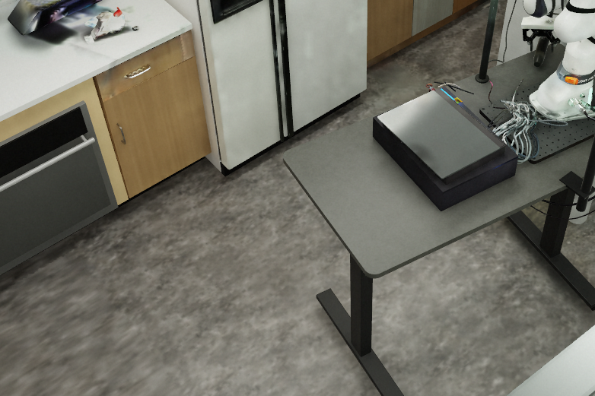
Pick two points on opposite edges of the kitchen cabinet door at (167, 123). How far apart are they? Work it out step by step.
True size ≈ 44.9 cm
Opposite edges: (114, 150), (203, 106)
Apparent size = √((203 - 114)² + (150 - 106)²) = 99 px
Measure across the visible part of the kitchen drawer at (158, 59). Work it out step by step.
True size ≈ 44.9 cm
Opposite edges: (98, 89), (193, 42)
Apparent size = √((193 - 98)² + (89 - 42)²) = 106 px
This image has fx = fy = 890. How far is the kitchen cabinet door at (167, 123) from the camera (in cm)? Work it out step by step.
Distance = focal length · true size / apparent size = 890 · 44.9 / 99 = 403.6 cm
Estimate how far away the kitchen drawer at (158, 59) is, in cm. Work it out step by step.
Distance = focal length · true size / apparent size = 890 · 44.9 / 106 = 377.0 cm
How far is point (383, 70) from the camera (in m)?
4.78
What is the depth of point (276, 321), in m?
3.71
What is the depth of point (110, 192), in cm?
392.1
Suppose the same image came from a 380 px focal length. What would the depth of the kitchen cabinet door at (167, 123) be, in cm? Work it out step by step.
Distance = focal length · true size / apparent size = 380 · 44.9 / 99 = 172.3 cm
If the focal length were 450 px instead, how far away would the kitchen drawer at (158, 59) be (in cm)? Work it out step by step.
Distance = focal length · true size / apparent size = 450 · 44.9 / 106 = 190.6 cm
